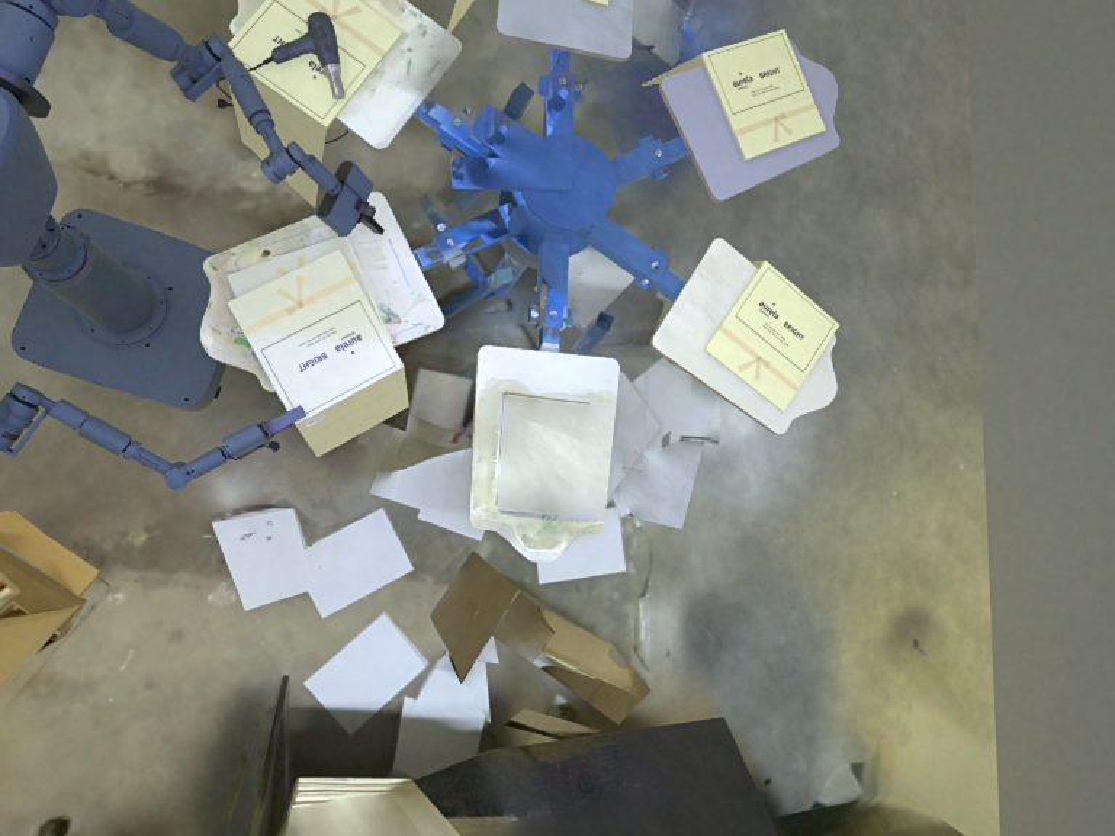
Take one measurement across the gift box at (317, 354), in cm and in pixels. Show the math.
Real size ≈ 29.4 cm
Endpoints: (271, 380), (378, 321)
Apparent size = √((378 − 271)² + (380 − 321)²) = 122 px
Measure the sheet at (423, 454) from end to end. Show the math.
Real size ≈ 32.0 cm
Endpoints: (404, 504), (435, 424)
Apparent size = √((435 − 404)² + (504 − 424)²) = 86 px
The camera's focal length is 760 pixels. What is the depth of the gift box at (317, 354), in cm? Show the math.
Distance = focal length × real size / apparent size = 760 × 29.4 / 122 = 183.1 cm
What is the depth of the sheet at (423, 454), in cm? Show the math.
Distance = focal length × real size / apparent size = 760 × 32.0 / 86 = 282.8 cm
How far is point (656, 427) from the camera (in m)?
3.072
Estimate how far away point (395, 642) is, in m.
2.750
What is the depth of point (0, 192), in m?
1.298
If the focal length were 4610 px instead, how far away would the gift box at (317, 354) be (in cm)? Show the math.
Distance = focal length × real size / apparent size = 4610 × 29.4 / 122 = 1110.9 cm
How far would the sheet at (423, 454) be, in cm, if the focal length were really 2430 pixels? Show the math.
Distance = focal length × real size / apparent size = 2430 × 32.0 / 86 = 904.2 cm
